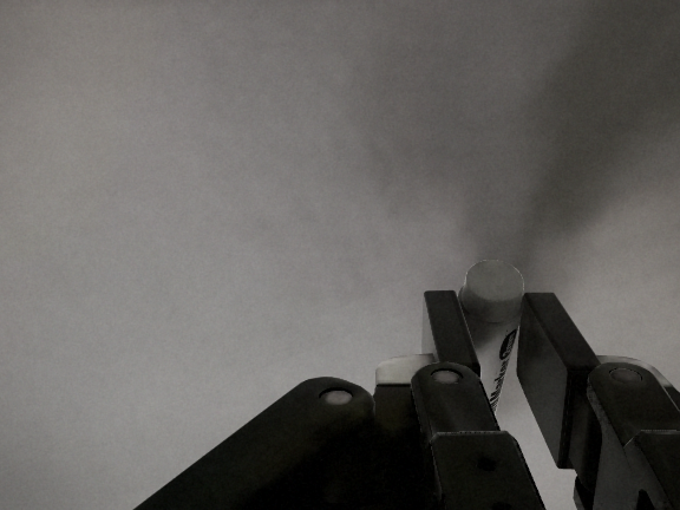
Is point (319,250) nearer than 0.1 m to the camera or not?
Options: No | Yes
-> No
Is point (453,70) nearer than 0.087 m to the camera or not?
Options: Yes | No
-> No
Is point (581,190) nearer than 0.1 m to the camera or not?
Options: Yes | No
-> No
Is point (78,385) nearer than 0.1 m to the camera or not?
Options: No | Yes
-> No
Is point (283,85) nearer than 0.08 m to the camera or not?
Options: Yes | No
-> No
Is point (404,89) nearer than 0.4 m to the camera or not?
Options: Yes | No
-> Yes
